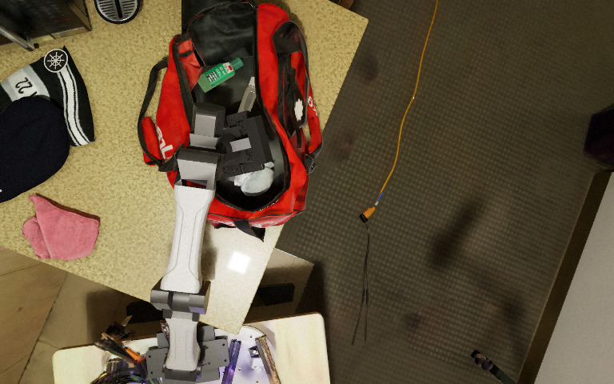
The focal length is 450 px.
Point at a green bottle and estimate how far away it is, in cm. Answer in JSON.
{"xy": [217, 75], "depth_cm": 104.6}
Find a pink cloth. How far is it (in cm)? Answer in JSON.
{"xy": [69, 237], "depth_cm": 100.3}
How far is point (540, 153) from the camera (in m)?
2.108
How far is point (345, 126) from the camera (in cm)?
199.3
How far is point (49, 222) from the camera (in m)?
0.993
